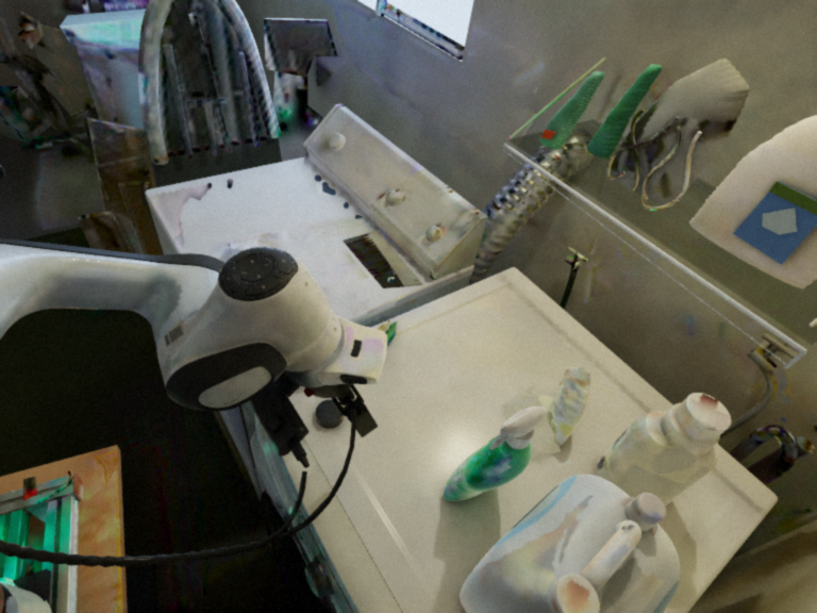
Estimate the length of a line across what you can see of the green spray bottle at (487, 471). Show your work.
True span ≈ 5.7 cm
Edge pixels: (474, 452), (498, 486)
Span in pixels = sqrt((498 - 474)^2 + (486 - 452)^2) = 42 px
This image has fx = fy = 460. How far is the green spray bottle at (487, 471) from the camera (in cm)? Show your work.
Depth = focal length * true span / span in pixels = 460 * 5.7 / 42 = 62.4 cm
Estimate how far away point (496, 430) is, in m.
0.83
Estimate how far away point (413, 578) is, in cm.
65.2
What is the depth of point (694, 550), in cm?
72.9
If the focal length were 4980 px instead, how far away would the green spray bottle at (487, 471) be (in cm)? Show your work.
Depth = focal length * true span / span in pixels = 4980 * 5.7 / 42 = 675.9 cm
